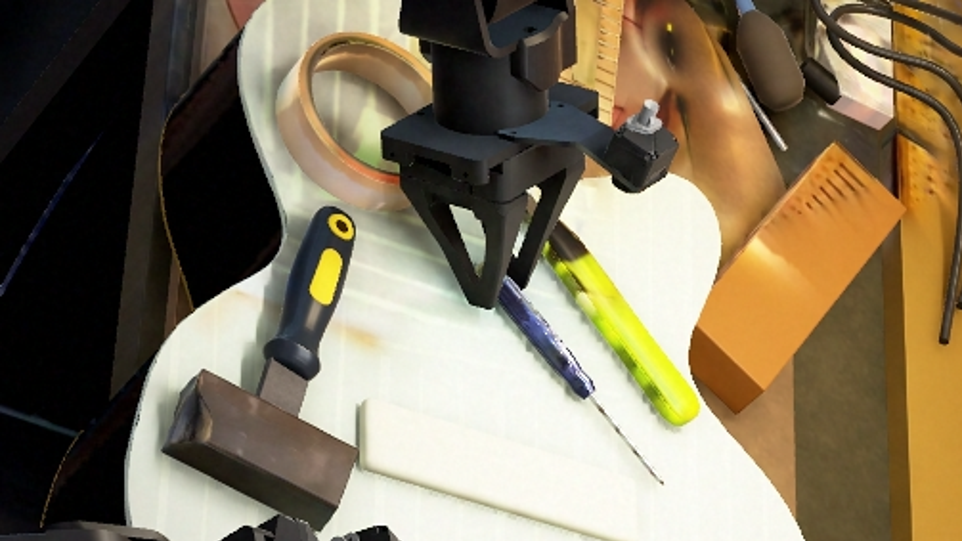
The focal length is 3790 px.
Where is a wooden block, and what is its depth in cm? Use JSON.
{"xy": [758, 343], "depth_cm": 212.9}
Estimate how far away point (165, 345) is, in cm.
179.5
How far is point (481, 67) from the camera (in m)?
1.84
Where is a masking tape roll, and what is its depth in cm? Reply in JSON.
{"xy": [299, 119], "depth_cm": 189.2}
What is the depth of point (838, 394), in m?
2.21
